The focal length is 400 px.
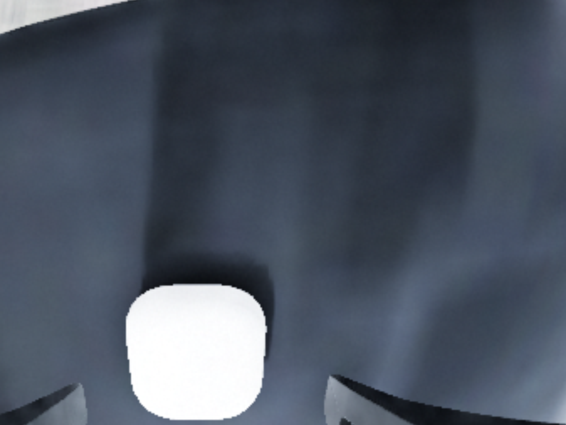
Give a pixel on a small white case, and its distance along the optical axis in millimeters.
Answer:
(183, 368), 135 millimeters

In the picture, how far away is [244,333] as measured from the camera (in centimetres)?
13.5

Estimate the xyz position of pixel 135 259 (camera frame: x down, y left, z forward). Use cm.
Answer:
(1.9, 5.4, 14.0)

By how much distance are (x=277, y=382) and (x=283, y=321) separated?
33 mm

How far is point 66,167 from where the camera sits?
126mm

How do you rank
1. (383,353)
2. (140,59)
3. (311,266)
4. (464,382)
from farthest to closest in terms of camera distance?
(464,382)
(383,353)
(311,266)
(140,59)

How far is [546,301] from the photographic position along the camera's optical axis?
0.642 ft

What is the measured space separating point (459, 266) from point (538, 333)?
9.6cm

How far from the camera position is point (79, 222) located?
0.132 meters

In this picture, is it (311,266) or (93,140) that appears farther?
(311,266)

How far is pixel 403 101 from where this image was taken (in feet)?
0.478

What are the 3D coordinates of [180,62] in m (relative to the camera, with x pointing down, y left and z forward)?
(-0.052, 0.035, 0.127)

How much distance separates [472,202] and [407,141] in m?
0.045

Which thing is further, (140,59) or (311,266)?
(311,266)

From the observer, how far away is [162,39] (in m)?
0.124

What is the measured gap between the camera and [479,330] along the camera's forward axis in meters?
0.187

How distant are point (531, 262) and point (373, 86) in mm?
131

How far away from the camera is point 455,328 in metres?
0.182
